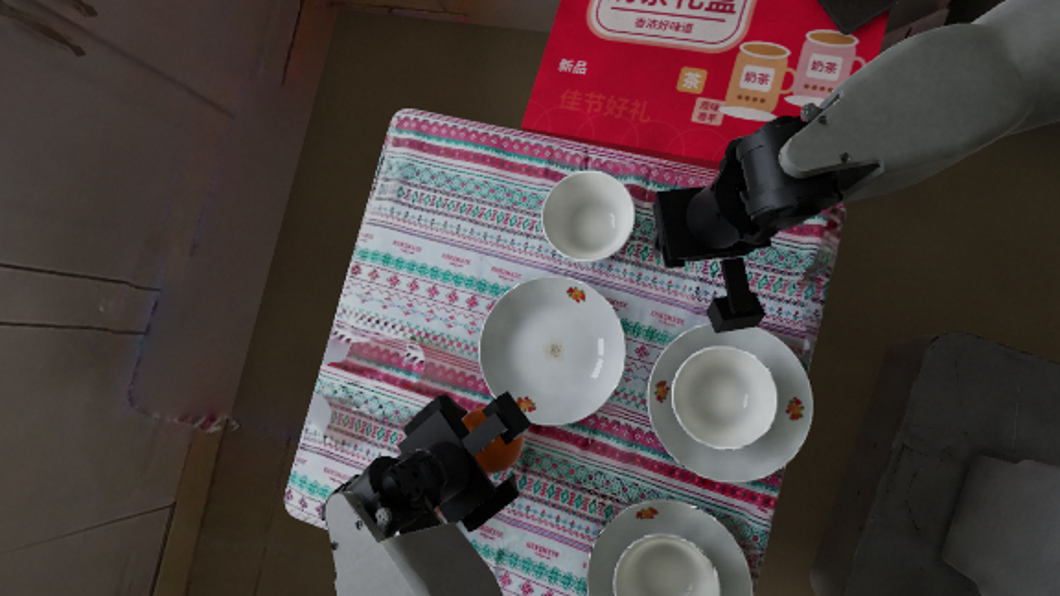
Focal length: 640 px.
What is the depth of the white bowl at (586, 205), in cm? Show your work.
Actual span ≈ 11.1 cm
Edges: (541, 217), (634, 217)
Apparent span = 634 − 541 = 93 px
Depth = focal length × actual span / apparent span = 640 × 11.1 / 93 = 76.4 cm
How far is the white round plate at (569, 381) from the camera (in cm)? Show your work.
Actual span ≈ 17.7 cm
Edges: (493, 307), (614, 391)
Apparent span = √((614 − 493)² + (391 − 307)²) = 147 px
Depth = focal length × actual span / apparent span = 640 × 17.7 / 147 = 77.1 cm
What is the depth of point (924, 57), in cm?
44.4
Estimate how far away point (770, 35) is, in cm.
80.0
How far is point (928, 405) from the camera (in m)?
0.971
